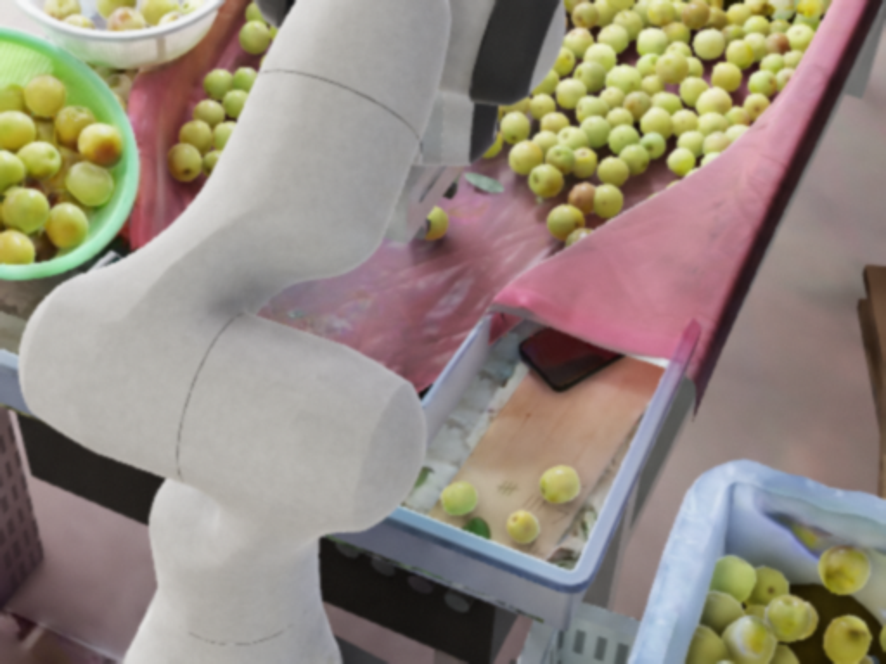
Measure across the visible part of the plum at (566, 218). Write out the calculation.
Actual size ≈ 3.8 cm
Opposite edges: (550, 232), (579, 209)
Size in the image = √((579 − 550)² + (232 − 209)²) = 37 px
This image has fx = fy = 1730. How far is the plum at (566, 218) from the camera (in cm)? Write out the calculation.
Distance from the camera = focal length × actual size ÷ size in the image = 1730 × 3.8 ÷ 37 = 177.7 cm
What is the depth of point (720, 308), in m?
1.628
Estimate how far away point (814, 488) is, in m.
1.398
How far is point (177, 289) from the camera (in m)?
1.012
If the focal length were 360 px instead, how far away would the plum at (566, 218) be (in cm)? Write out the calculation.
Distance from the camera = focal length × actual size ÷ size in the image = 360 × 3.8 ÷ 37 = 37.0 cm
